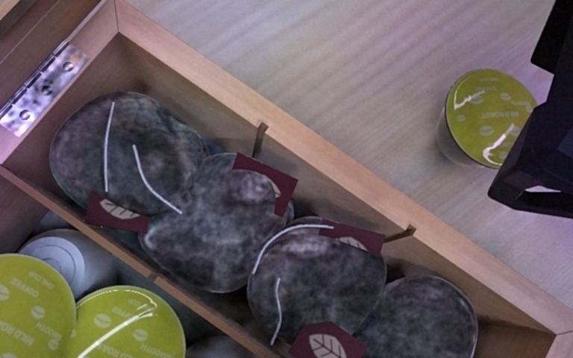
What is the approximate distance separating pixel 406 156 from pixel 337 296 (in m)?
0.108

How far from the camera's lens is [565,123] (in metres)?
0.130

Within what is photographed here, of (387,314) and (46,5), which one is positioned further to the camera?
(387,314)

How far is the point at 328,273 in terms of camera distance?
20.1 cm

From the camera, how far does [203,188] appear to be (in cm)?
20.5

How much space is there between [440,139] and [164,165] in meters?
0.149

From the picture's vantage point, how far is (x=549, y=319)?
0.194 m

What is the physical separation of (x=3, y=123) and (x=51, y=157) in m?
0.021

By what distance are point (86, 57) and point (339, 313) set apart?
0.466ft

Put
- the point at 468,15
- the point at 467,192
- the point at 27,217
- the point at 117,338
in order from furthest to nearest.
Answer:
1. the point at 468,15
2. the point at 467,192
3. the point at 27,217
4. the point at 117,338

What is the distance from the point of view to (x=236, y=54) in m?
0.283

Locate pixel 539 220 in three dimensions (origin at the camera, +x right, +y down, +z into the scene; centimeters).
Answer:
(14.1, 2.3, 28.3)

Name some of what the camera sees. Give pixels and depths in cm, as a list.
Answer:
- grey tea bag (107,159): 19.6 cm

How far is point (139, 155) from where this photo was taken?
19.9 centimetres

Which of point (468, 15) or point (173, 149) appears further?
point (468, 15)

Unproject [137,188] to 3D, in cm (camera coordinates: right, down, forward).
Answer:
(-5.8, 0.4, 19.6)

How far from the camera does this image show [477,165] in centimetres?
26.3

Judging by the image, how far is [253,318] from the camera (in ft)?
0.809
